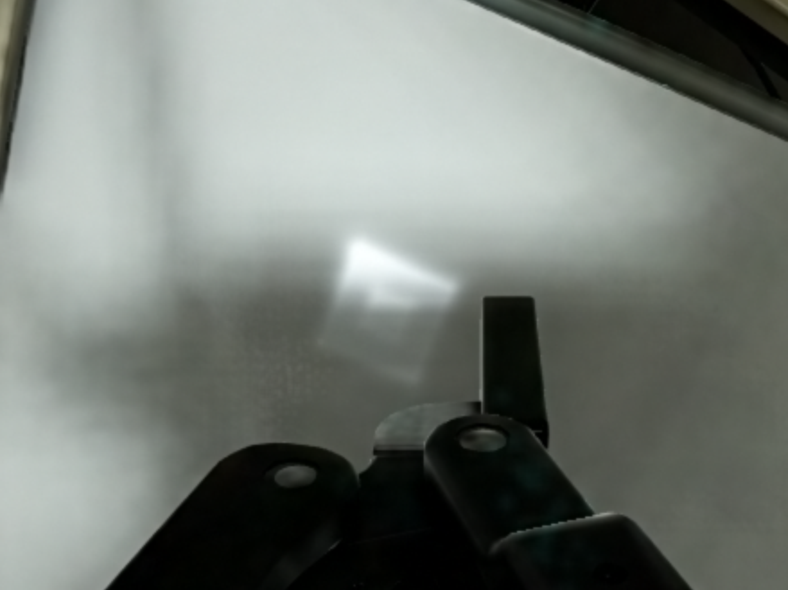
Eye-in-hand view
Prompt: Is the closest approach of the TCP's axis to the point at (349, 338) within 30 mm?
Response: no

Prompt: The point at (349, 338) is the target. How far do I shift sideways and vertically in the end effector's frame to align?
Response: left: 55 mm and down: 18 mm

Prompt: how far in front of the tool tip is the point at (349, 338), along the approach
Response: 47 mm

